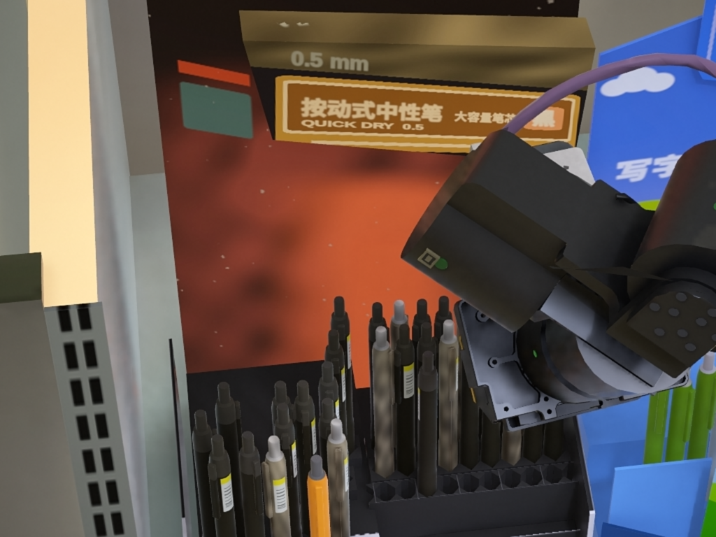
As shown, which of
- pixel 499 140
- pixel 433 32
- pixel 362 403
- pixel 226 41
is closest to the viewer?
pixel 499 140

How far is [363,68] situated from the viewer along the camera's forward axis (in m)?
1.015

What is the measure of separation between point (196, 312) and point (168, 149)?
0.137 metres

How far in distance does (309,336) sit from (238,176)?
0.467 ft

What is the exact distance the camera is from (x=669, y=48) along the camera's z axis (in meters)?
1.044

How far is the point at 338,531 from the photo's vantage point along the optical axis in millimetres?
1079

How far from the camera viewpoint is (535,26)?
101.9 cm

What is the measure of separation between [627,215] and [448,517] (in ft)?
1.206

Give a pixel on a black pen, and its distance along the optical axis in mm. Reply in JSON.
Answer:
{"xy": [403, 373], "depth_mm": 1101}

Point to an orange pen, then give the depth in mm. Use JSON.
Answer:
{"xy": [318, 481], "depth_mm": 1026}

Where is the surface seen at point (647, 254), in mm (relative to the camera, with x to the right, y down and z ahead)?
(114, -6, 776)

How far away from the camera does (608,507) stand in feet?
3.860

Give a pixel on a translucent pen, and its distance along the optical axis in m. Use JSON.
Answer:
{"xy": [385, 465], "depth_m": 1.147}

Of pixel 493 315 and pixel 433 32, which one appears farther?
pixel 433 32

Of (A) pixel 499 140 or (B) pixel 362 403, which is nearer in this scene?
(A) pixel 499 140

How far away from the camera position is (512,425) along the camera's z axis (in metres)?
0.949

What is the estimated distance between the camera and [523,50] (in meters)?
1.009

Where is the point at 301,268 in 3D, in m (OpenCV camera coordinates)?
(-0.035, 0.000, 1.205)

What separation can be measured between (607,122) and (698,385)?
0.498 feet

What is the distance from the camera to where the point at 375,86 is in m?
1.024
